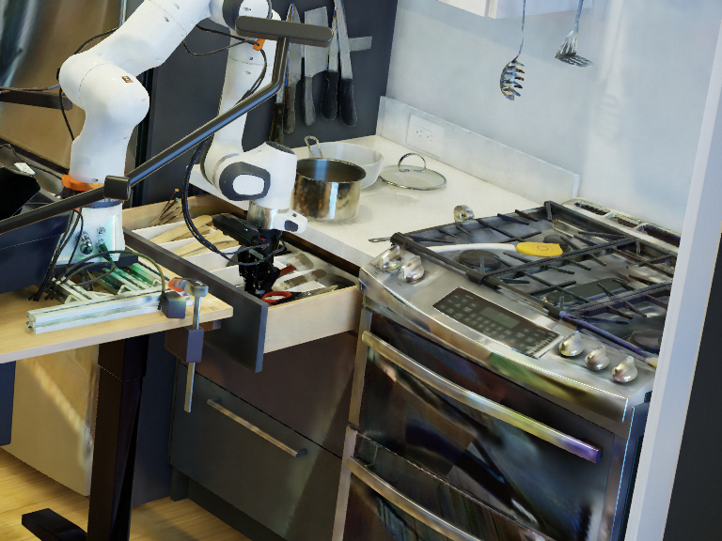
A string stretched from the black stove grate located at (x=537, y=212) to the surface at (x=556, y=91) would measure thirty-three centimetres.
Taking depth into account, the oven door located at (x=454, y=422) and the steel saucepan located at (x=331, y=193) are sixty-three centimetres apart.
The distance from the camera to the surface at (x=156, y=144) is four hundred seventy-four centimetres.
